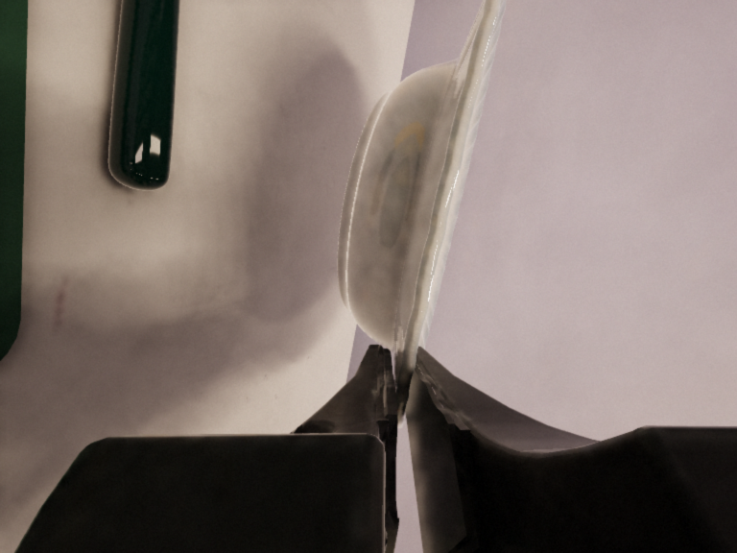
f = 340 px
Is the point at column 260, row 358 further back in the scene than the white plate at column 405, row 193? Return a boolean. true
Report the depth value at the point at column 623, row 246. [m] 0.369
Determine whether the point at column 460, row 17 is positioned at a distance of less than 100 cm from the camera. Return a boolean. true
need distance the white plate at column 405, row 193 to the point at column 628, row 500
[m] 0.101
